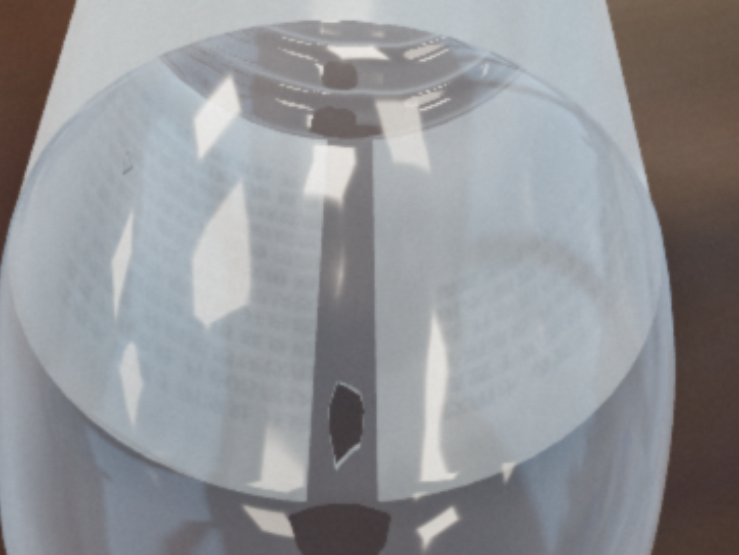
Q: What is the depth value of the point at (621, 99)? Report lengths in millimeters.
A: 141
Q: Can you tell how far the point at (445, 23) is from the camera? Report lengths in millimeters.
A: 123
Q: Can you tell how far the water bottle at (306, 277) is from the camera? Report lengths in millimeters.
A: 104
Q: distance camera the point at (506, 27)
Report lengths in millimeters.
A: 128
